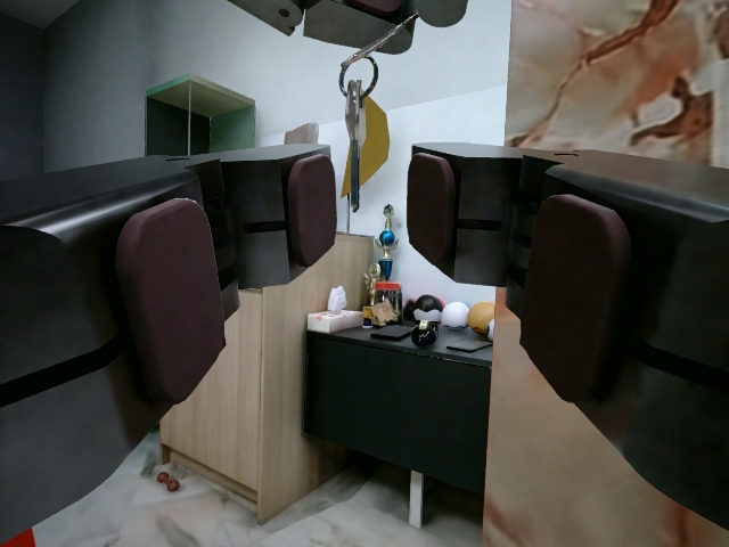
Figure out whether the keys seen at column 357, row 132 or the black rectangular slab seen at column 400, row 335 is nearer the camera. The keys.
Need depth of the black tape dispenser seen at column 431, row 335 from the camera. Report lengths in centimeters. 117.2 cm.
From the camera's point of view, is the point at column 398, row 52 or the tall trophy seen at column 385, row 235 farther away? The tall trophy seen at column 385, row 235.
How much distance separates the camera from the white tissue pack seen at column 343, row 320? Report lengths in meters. 1.386 m.
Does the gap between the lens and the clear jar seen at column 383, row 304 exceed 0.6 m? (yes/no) Yes.
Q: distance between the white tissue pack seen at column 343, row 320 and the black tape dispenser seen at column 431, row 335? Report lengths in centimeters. 33.9 cm.
